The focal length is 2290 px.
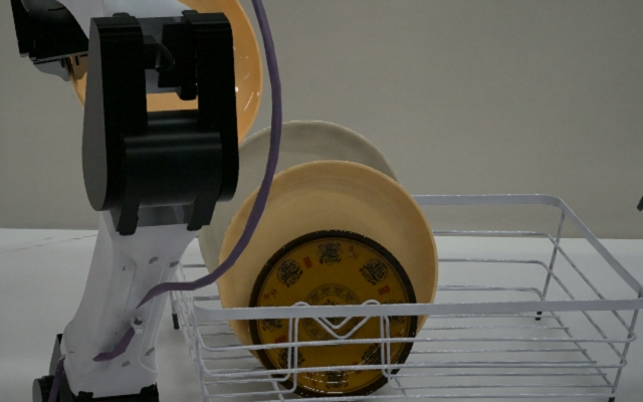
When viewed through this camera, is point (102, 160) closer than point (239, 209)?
Yes

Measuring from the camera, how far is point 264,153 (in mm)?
2132

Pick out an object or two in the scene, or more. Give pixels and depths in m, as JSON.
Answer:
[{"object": "white wire dish rack", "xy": [350, 312], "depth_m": 1.908}]

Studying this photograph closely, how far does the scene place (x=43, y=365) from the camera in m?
2.066

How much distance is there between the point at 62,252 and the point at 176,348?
11.58 inches

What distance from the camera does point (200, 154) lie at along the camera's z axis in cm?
147.4

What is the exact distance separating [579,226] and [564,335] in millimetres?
114

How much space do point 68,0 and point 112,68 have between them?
0.160m

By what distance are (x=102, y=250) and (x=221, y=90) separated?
156mm

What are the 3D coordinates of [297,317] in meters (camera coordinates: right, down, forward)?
(-0.020, 0.096, 1.901)

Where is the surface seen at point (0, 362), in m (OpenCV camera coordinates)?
(-0.290, 0.146, 2.069)

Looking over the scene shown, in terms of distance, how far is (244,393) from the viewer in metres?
1.944

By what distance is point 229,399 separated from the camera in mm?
2008

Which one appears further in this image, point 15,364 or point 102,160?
point 15,364

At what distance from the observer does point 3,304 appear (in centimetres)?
221.5

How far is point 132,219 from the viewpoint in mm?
1488

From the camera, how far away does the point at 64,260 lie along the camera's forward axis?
2.346 meters
